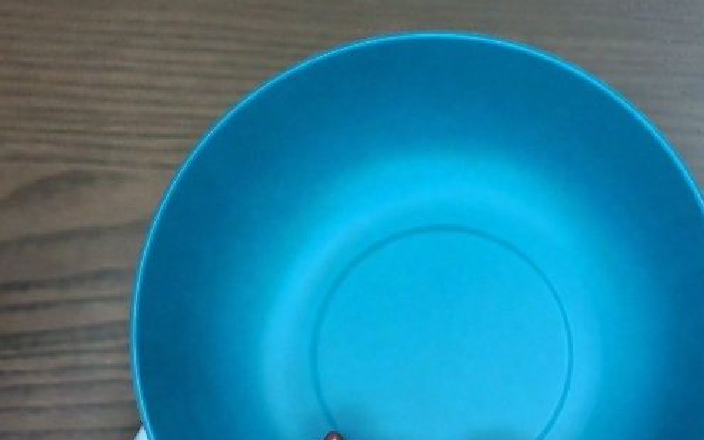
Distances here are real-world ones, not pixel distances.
A straight line from point (359, 102) to point (256, 60) would be 3.7 inches long.
Point (393, 396) is at a depth of 23.9 inches.
The z-distance from the camera to point (344, 137) is 23.9 inches.
The range from the camera to point (77, 402) is 25.9 inches.
Point (507, 345) is at a depth of 23.9 inches.
The camera is separated from point (359, 102) by 23.3 inches.
